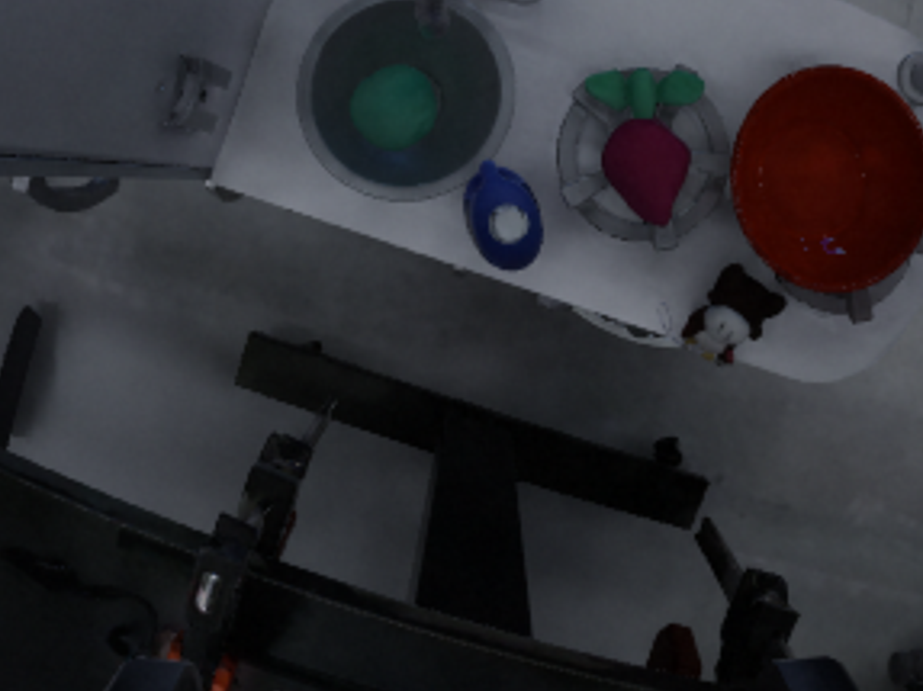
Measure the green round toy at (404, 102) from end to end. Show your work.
Actual size ≈ 6.9 cm
Edge pixels: (354, 128), (434, 88)
Size in pixels = √((434 - 354)² + (128 - 88)²) = 89 px
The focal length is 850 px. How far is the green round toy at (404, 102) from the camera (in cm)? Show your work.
Distance = focal length × actual size / size in pixels = 850 × 6.9 / 89 = 65.9 cm
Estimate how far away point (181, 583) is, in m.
0.34
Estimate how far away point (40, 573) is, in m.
0.34
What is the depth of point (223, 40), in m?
0.55
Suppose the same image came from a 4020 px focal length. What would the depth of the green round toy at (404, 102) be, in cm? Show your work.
Distance = focal length × actual size / size in pixels = 4020 × 6.9 / 89 = 311.7 cm
